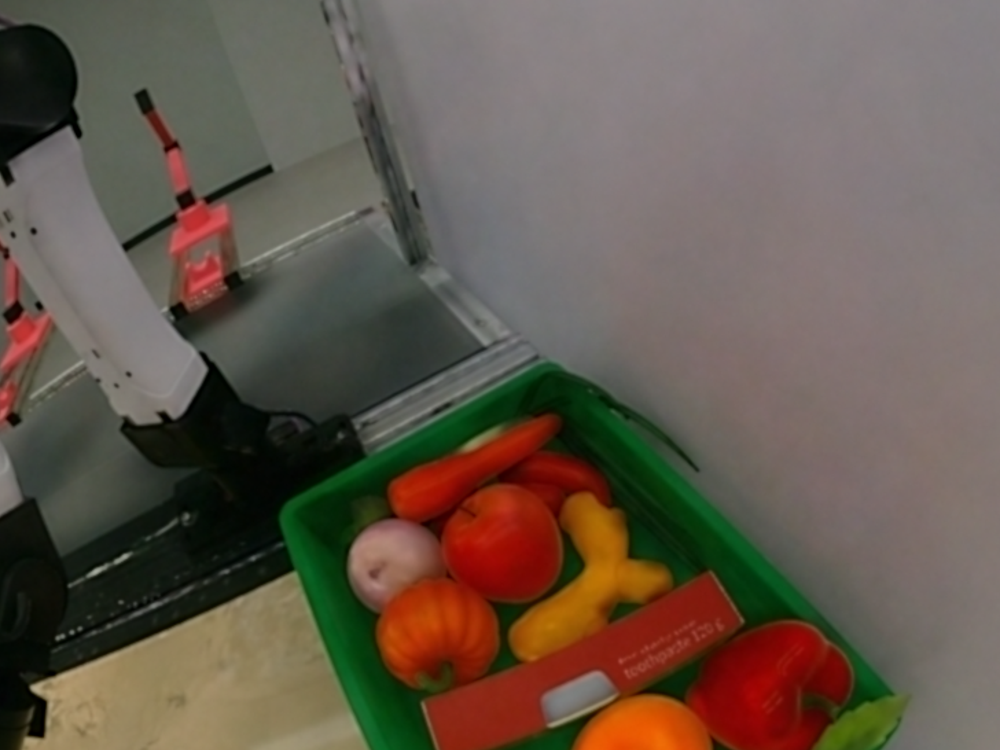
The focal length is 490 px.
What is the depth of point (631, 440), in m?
0.32
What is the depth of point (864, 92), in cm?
9.9
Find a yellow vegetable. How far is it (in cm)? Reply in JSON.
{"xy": [587, 594], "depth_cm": 28.1}
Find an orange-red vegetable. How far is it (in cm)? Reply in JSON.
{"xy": [489, 458], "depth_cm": 35.0}
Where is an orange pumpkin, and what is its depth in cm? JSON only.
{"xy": [445, 649], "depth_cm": 24.8}
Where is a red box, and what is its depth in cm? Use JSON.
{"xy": [617, 657], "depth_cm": 23.3}
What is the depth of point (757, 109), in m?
0.14
